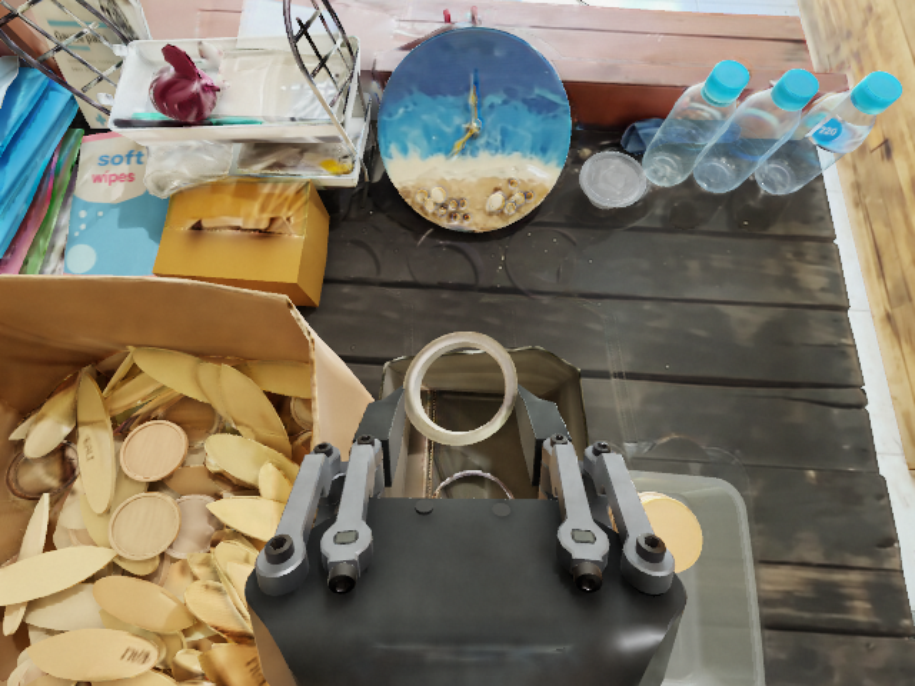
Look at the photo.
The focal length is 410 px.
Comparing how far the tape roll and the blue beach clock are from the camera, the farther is the blue beach clock.
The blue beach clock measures 20.0 cm across.
